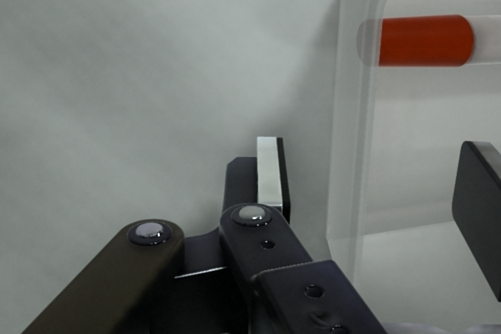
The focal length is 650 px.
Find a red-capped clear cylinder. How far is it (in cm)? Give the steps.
Position in the image: (453, 45)
Edge pixels: (500, 15), (500, 63)
Size in pixels = 63 - 15 = 48 px
Actual size ≈ 1.5 cm
Distance from the camera = focal length * actual size / size in pixels = 650 * 1.5 / 48 = 20.3 cm
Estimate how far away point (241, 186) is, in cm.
14.2
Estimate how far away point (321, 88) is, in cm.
19.9
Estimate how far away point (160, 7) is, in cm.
17.5
